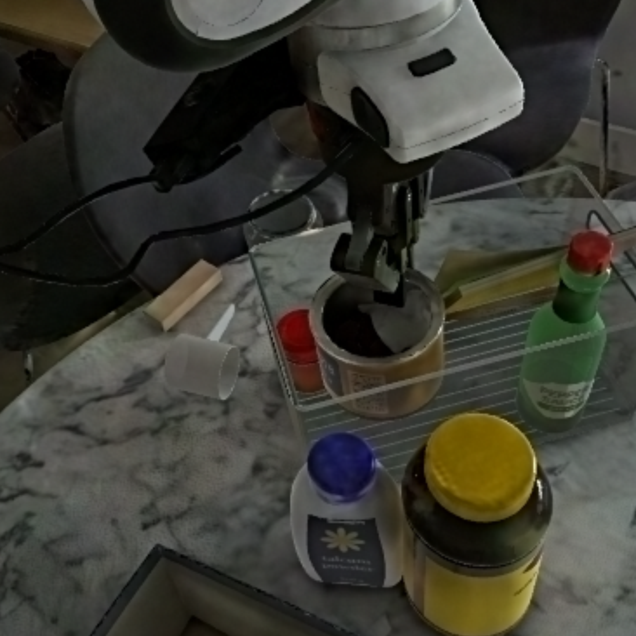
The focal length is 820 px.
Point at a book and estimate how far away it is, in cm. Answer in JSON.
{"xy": [473, 280], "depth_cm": 51.8}
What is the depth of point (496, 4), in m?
1.49
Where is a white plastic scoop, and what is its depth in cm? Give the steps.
Location: (185, 371)
Endpoints: (172, 342), (239, 354)
Size in pixels = sqrt((239 - 172)**2 + (354 - 342)**2) = 68 px
Actual size ~ 5.8 cm
Distance from the camera = focal length * actual size / size in pixels = 820 * 5.8 / 68 = 69.9 cm
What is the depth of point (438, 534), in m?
0.43
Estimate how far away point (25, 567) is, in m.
0.60
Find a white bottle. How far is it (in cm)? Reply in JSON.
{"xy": [350, 541], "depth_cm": 48.9}
